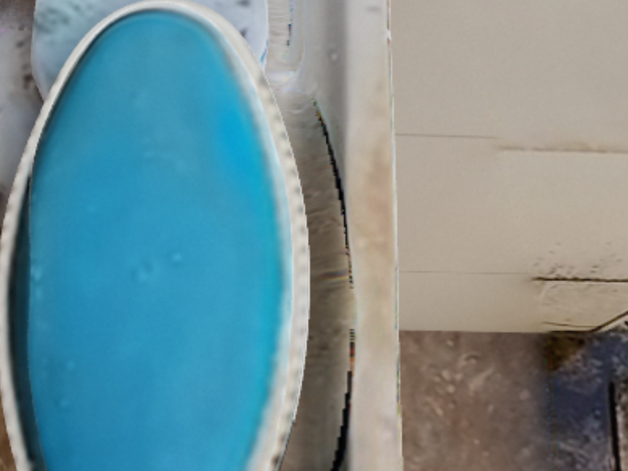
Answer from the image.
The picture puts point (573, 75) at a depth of 48.5cm.
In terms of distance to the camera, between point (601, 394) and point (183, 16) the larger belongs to point (601, 394).
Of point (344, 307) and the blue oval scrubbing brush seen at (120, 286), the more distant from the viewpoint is point (344, 307).
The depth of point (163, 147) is 19.8cm.
